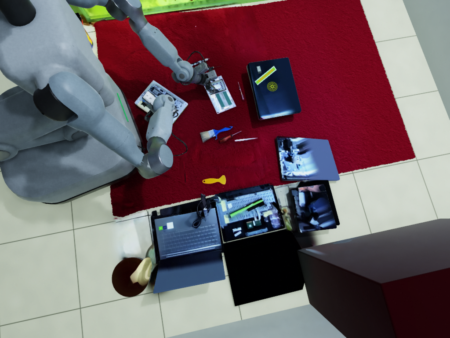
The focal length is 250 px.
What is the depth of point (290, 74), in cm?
140.4
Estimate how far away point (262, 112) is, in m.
1.36
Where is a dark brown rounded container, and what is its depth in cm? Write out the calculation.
Pixel: (130, 280)
Edge pixels: (131, 257), (132, 296)
Apparent size = sqrt((132 - 131)**2 + (296 - 257)**2) = 39 px
Physical size ~ 18.1 cm
Distance from the camera = focal length * physical size / apparent size = 250 * 18.1 / 39 = 116.0 cm
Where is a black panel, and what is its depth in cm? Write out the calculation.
Pixel: (258, 275)
Edge pixels: (228, 275), (298, 258)
Apparent size = sqrt((298 - 228)**2 + (275 - 258)**2) = 72 px
Physical size ~ 37.7 cm
Distance from the camera = focal length * physical size / apparent size = 250 * 37.7 / 72 = 130.9 cm
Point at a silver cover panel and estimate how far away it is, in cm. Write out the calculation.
Pixel: (225, 102)
Edge pixels: (211, 102), (230, 94)
Apparent size = sqrt((230 - 211)**2 + (102 - 94)**2) = 21 px
Physical size ~ 12.2 cm
Distance from the camera = focal length * physical size / apparent size = 250 * 12.2 / 21 = 145.2 cm
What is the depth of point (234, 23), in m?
1.58
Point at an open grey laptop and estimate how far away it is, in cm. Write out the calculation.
Pixel: (185, 254)
Edge pixels: (177, 215), (190, 286)
Apparent size = sqrt((190 - 177)**2 + (286 - 215)**2) = 72 px
Physical size ~ 36.3 cm
Distance from the camera = focal length * physical size / apparent size = 250 * 36.3 / 72 = 126.0 cm
